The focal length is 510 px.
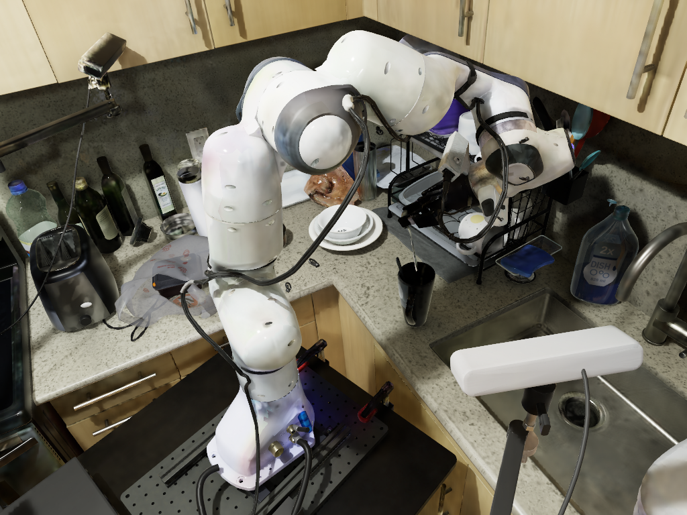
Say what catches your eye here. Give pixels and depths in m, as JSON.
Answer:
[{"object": "clear plastic bottle", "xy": [31, 216], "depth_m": 1.473}]

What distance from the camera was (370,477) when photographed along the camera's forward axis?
39.46 inches

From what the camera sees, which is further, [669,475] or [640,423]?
[640,423]

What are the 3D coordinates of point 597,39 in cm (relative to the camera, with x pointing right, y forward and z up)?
(39.6, 79.9, 34.1)

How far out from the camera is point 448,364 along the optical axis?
134.1cm

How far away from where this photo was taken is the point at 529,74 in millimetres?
945

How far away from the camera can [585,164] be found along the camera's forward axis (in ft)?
3.850

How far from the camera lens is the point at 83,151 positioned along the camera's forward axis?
5.035 ft

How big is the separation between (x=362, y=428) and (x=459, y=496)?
34.9cm

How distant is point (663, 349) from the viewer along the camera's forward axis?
1174 mm

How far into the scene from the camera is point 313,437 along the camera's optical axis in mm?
1004

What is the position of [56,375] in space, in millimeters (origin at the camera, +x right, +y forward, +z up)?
(-697, 1243, -288)

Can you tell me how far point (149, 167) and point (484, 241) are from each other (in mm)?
1035

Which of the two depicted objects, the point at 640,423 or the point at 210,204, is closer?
the point at 210,204

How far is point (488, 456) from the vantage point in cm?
100.7

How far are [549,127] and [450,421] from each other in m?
0.687

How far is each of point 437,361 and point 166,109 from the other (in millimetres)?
1107

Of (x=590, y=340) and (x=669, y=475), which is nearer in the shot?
(x=590, y=340)
